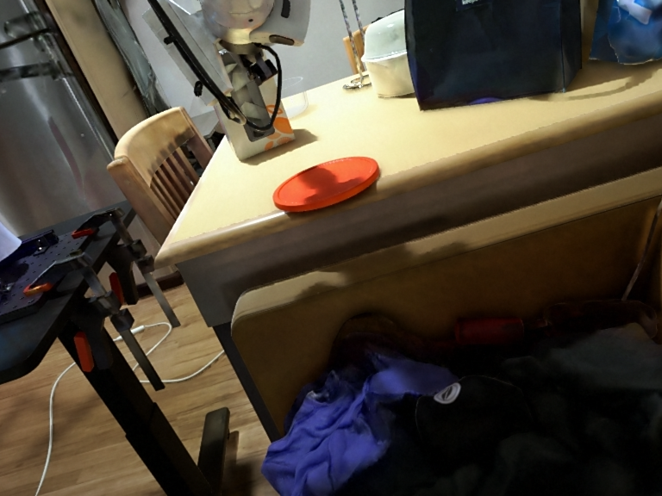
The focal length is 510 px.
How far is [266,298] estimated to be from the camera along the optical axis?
67.5cm

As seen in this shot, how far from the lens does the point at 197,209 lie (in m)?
0.827

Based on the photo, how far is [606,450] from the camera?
453 mm

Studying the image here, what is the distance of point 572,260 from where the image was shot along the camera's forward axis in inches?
24.89

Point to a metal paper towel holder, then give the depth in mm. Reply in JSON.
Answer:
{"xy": [355, 80], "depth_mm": 1352}

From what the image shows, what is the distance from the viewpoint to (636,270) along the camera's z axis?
0.637 m

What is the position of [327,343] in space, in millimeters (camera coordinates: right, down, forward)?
(-4, 126, 677)

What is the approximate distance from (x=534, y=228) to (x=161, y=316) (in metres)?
1.952

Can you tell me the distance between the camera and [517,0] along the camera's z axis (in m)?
0.763

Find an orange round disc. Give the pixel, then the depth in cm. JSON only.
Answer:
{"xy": [308, 194], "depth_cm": 70.6}

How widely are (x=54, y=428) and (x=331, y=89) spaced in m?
1.476

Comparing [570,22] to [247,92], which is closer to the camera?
[570,22]

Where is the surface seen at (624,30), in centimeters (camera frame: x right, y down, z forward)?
(43.4, -32.2, 74.8)

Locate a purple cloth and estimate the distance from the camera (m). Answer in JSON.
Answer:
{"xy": [322, 431], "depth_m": 0.608}

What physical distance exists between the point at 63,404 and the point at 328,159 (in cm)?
161.5

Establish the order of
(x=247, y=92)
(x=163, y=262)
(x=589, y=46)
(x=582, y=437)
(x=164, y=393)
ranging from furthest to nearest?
(x=164, y=393) → (x=247, y=92) → (x=589, y=46) → (x=163, y=262) → (x=582, y=437)

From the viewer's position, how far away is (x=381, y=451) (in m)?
0.537

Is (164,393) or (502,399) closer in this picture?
(502,399)

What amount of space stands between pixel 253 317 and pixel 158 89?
2.242 metres

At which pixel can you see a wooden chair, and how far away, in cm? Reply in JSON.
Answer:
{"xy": [159, 190], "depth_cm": 101.6}

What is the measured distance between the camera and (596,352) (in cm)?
56.7
